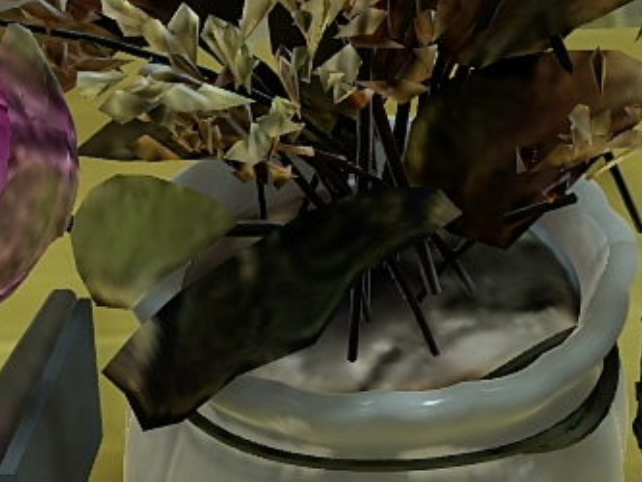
Point (461,359) vs point (4,454): is the first one nearer the camera?
Answer:
nope
Distance of point (531,284) from the lens? Roughly is fine. Write numbers in words.
Answer:
twenty-two centimetres
What's the camera depth reading for point (344,259)? Roughly is fine. Write numbers in words.
Answer:
seventeen centimetres
Report the point-to-point distance between point (91,41) and point (461,359). Roughly is fine. Write numbers in words.
Answer:
seven centimetres
which is nearer, point (544,26) or point (519,274)
Answer:
point (544,26)
Using depth, how far is point (4,454) from point (531,284)? Roughly is fine. Write numbers in words.
Answer:
ten centimetres
Roughly how far is point (519,274) from point (544,26) in the actual scene? Roughly is fine. Write numbers in words.
Answer:
five centimetres
does point (91,41) exceed 20 centimetres in distance from the camera
Answer:
nope
